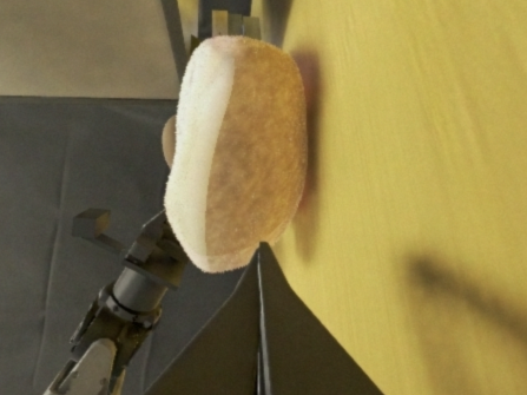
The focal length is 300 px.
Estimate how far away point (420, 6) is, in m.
0.110
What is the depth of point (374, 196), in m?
0.144
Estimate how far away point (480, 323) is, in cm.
8.5
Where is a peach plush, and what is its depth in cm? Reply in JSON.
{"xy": [238, 201], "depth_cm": 20.7}
